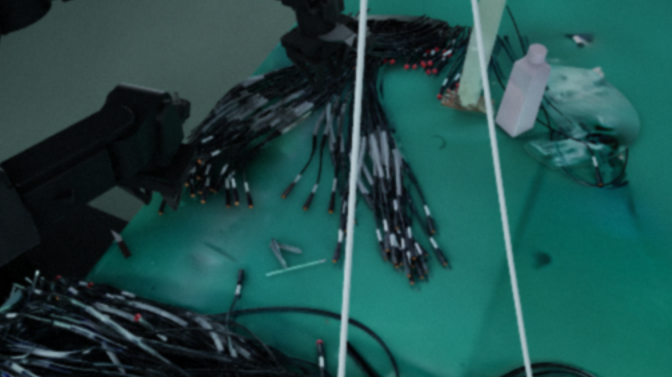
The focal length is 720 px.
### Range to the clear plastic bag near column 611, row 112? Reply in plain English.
In this image, the depth of the clear plastic bag near column 611, row 112 is roughly 1.4 metres.

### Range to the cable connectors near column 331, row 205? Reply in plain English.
In this image, the depth of the cable connectors near column 331, row 205 is roughly 1.2 metres.

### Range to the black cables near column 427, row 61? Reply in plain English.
In this image, the depth of the black cables near column 427, row 61 is roughly 1.4 metres.

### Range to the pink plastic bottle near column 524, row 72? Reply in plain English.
In this image, the depth of the pink plastic bottle near column 524, row 72 is roughly 1.2 metres.

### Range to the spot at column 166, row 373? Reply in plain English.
In this image, the depth of the spot at column 166, row 373 is roughly 1.0 metres.

